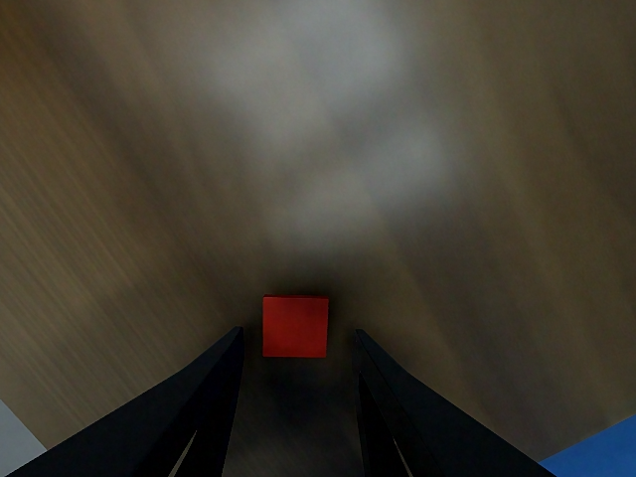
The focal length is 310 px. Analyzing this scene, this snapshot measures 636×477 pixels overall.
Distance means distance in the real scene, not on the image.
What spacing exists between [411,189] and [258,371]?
9.7 centimetres

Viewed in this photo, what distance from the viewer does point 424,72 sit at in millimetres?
109

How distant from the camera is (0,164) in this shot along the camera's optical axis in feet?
0.37

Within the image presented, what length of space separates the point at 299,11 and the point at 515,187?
101mm

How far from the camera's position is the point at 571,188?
11.9 cm

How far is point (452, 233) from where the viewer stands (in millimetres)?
122

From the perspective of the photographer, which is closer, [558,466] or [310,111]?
[310,111]

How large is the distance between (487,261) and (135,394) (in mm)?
157

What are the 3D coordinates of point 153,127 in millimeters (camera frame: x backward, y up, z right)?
(-111, 40, -59)

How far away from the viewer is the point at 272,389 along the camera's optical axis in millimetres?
133

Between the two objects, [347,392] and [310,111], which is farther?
[347,392]

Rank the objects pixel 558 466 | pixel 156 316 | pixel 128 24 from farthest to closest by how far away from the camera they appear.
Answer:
pixel 558 466, pixel 156 316, pixel 128 24

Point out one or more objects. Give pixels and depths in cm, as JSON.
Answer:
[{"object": "red square tile", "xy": [283, 324], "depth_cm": 12.3}]

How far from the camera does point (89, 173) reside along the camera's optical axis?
0.11 m

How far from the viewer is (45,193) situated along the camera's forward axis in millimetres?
114

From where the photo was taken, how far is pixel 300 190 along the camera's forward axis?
117mm

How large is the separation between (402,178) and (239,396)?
11.3 cm

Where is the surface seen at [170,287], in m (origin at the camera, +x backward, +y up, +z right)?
(-0.123, -0.020, -0.058)
